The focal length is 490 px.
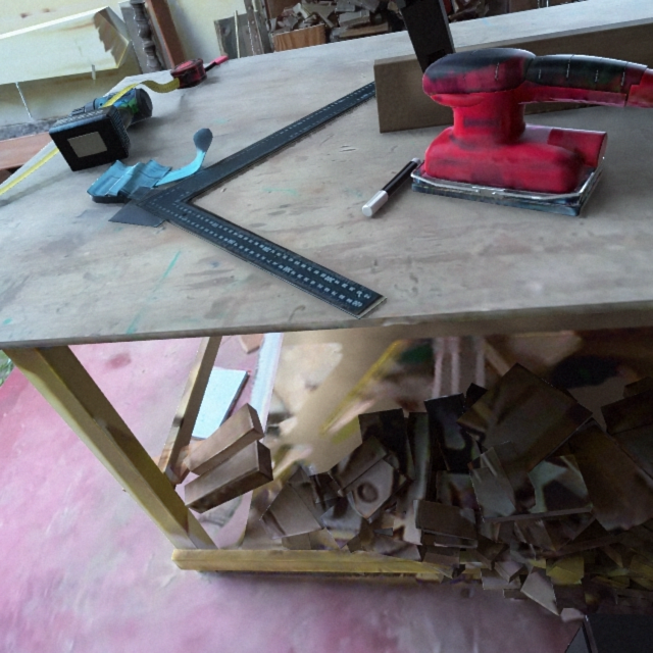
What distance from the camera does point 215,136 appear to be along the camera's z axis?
0.85 metres

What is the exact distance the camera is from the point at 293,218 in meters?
0.60

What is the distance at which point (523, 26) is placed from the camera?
39.87 inches

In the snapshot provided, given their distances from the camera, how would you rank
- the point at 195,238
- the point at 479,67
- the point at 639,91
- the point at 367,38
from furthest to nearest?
the point at 367,38
the point at 195,238
the point at 479,67
the point at 639,91

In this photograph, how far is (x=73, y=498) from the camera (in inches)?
52.34

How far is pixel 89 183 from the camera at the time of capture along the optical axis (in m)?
0.79

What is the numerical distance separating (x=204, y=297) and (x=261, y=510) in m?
0.75

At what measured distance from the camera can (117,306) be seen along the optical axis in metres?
0.53

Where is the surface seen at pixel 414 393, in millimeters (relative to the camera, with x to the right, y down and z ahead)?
(230, 175, 1284)

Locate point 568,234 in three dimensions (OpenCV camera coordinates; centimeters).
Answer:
(24.1, -9.2, 48.9)

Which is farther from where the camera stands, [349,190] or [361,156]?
[361,156]

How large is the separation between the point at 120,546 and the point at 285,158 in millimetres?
1020

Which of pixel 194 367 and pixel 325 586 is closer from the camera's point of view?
pixel 325 586

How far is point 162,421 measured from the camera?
1473 millimetres

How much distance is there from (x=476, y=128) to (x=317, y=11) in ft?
5.97

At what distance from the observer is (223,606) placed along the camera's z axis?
41.87 inches

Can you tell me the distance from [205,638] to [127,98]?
1090 millimetres
